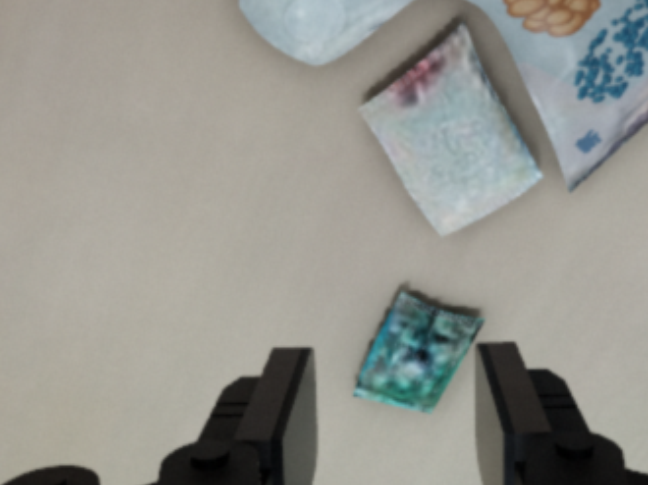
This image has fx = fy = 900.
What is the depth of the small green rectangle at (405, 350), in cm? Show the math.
Physical span ≈ 3.6 cm
Edge pixels: (377, 336), (453, 374)
Span in the image = sqrt((453 - 377)^2 + (374 - 336)^2) = 85 px
Depth = focal length * physical span / span in the image = 900 * 3.6 / 85 = 38.1 cm
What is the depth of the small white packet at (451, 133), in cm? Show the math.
Physical span ≈ 4.5 cm
Edge pixels: (396, 168), (500, 103)
Span in the image = sqrt((500 - 396)^2 + (168 - 103)^2) = 123 px
Depth = focal length * physical span / span in the image = 900 * 4.5 / 123 = 32.9 cm
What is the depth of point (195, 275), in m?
0.358
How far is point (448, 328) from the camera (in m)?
0.363
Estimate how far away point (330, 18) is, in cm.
29.3
